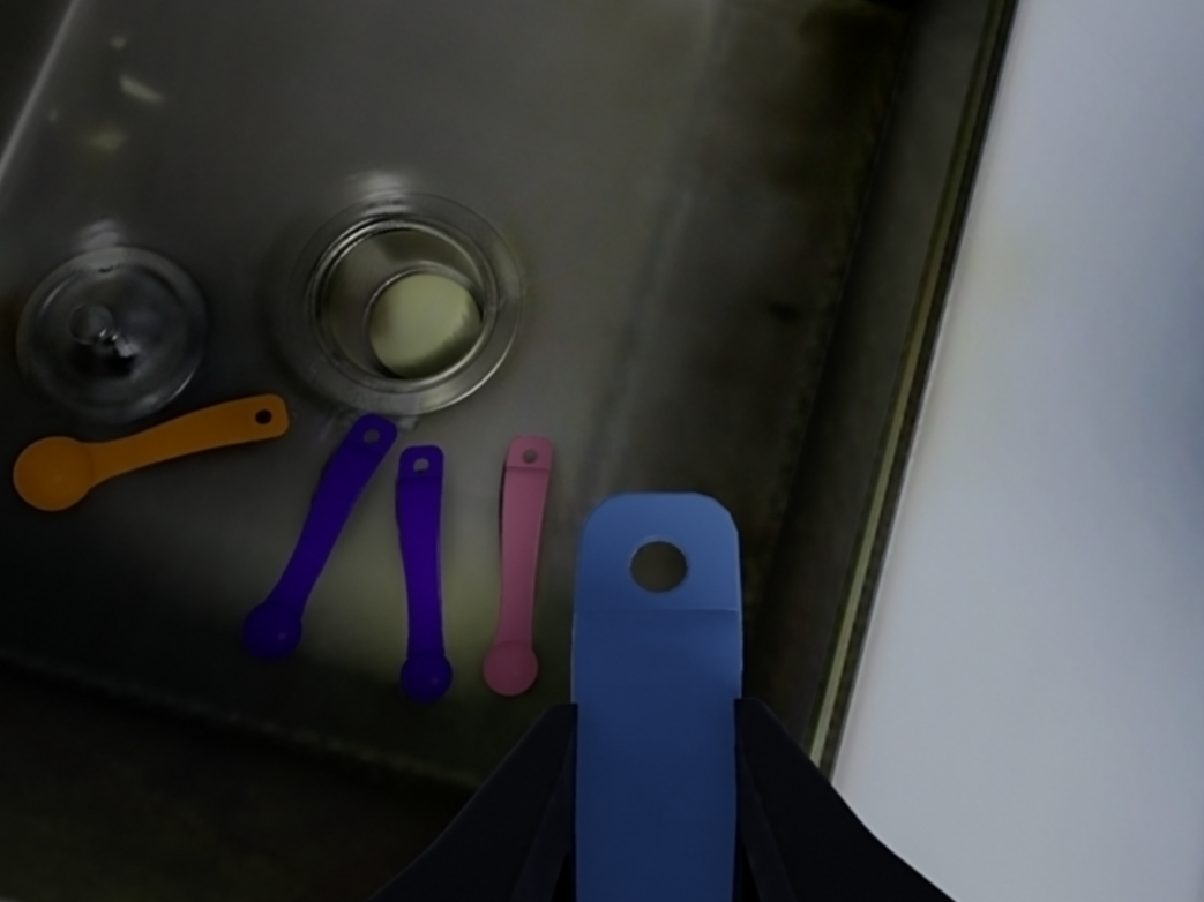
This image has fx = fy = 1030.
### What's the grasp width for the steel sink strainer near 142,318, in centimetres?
about 7.8 cm

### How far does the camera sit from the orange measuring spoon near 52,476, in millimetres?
about 414 mm

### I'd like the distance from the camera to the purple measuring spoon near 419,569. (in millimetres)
about 423 mm

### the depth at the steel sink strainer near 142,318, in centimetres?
about 43.5 cm

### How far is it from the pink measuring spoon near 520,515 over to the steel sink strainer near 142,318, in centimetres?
about 18.0 cm

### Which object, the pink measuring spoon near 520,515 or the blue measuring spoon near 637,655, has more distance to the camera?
the pink measuring spoon

